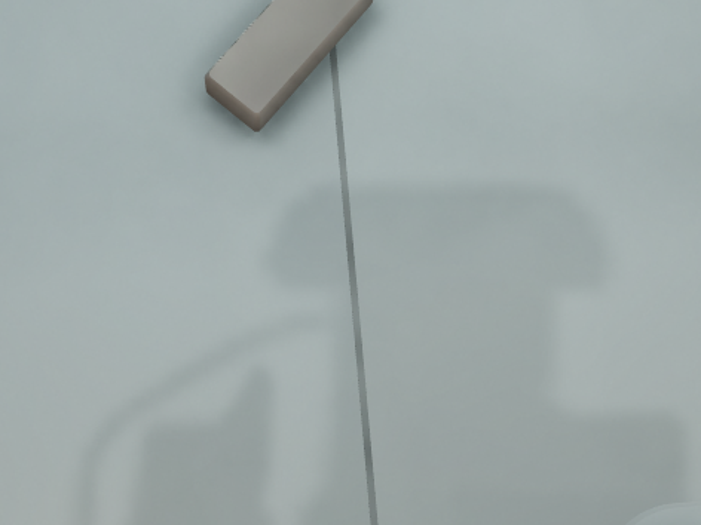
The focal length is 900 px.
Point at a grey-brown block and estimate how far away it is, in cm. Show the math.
Location: (281, 52)
Opposite edges: (261, 11), (319, 62)
Apparent size = √((319 - 261)² + (62 - 11)²) = 77 px
Real size ≈ 2.0 cm
Depth = focal length · real size / apparent size = 900 · 2.0 / 77 = 23.4 cm
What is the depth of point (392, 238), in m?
0.24
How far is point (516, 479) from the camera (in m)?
0.24
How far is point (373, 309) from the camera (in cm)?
24.0
